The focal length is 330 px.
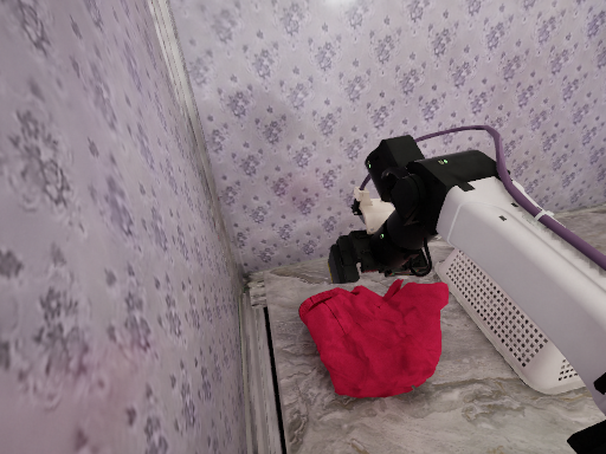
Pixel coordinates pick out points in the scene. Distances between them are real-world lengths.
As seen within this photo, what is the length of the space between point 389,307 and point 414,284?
66 millimetres

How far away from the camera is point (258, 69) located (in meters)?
0.608

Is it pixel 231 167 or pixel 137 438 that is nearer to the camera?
pixel 137 438

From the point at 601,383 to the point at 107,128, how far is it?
36.5 centimetres

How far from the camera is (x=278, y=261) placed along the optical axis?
0.892 m

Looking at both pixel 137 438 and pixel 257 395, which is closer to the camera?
pixel 137 438

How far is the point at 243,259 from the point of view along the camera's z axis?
0.863 metres

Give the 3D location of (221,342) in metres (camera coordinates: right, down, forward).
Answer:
(-0.137, 0.195, 0.563)

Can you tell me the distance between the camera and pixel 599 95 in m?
0.795

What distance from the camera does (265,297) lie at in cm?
82.7

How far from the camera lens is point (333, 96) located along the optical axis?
66.4cm

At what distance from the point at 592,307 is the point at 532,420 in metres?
0.496

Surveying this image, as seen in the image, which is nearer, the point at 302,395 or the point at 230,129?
the point at 302,395

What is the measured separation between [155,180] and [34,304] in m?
0.231

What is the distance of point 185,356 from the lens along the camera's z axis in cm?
34.3

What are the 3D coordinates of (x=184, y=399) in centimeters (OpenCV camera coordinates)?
(-11.2, 16.2, 31.4)

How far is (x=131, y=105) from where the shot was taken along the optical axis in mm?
322
